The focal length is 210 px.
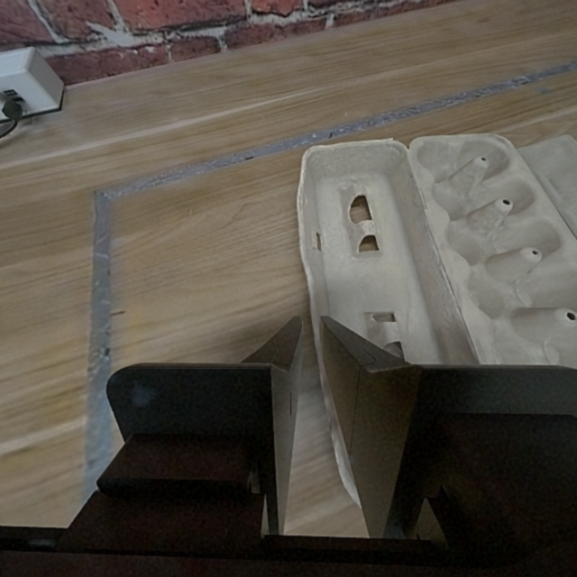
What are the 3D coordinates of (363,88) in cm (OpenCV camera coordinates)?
(11.3, -30.0, 31.2)

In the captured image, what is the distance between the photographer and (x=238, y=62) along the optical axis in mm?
350

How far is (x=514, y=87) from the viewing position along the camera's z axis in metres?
0.300

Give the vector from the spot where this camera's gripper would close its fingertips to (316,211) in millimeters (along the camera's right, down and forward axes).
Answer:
(19, -104, 118)

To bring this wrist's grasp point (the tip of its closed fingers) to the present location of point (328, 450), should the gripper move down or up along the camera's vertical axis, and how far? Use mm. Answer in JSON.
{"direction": "down", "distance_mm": 100}

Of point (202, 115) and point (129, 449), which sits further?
point (202, 115)

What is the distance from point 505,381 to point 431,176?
229 millimetres

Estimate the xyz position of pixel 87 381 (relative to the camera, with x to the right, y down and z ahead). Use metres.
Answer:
(-0.170, 0.079, 0.176)

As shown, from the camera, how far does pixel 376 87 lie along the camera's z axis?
0.311 meters

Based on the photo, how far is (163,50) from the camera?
13.83 inches

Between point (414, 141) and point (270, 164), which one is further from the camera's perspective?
point (270, 164)

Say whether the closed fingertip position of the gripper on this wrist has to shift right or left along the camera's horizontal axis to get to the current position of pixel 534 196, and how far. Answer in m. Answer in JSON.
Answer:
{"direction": "right", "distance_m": 0.212}

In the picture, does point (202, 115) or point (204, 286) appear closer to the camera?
point (204, 286)

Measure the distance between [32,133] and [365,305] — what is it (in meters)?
0.512

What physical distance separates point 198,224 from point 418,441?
0.251m

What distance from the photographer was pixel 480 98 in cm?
29.4

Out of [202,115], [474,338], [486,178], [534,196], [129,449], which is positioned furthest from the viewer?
[202,115]

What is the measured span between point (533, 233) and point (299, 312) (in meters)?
0.223

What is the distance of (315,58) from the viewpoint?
0.347m

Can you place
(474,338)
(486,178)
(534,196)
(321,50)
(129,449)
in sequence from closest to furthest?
(129,449)
(474,338)
(534,196)
(486,178)
(321,50)

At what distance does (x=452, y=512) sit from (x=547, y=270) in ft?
0.792

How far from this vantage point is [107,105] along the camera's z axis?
12.50 inches

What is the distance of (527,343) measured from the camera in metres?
0.156

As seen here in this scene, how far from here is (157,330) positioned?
190 mm

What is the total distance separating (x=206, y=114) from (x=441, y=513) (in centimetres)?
41.8

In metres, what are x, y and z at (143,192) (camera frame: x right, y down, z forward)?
(-0.175, -0.116, 0.251)

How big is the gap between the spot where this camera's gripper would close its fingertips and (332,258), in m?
0.116
